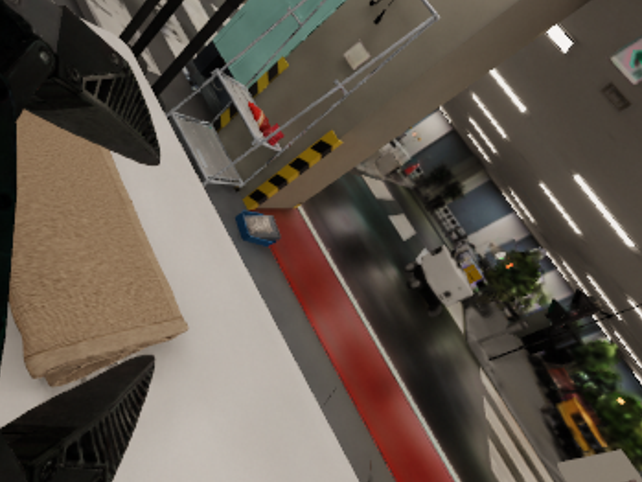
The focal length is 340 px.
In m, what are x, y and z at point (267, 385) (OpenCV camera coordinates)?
(-0.095, 0.212, 0.533)

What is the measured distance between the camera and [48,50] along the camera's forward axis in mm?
86

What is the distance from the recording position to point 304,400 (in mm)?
589

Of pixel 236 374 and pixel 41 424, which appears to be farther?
pixel 236 374

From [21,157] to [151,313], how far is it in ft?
0.73

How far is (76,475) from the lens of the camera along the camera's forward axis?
0.335ft

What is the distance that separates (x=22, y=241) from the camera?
0.29 m

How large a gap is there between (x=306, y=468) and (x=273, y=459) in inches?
2.71

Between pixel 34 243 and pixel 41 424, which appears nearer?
pixel 41 424

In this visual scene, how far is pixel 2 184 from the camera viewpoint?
0.06 m

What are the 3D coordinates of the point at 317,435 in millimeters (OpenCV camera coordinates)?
(-22, 300, 574)

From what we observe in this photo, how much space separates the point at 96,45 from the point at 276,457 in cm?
51.7

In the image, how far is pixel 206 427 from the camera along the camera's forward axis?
41.3cm

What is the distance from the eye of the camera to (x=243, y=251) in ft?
6.77

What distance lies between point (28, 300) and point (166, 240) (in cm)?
23.5

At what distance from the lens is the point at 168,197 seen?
1.789 ft

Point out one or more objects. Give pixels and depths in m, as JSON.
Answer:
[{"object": "rack", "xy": [256, 135], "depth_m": 1.935}]
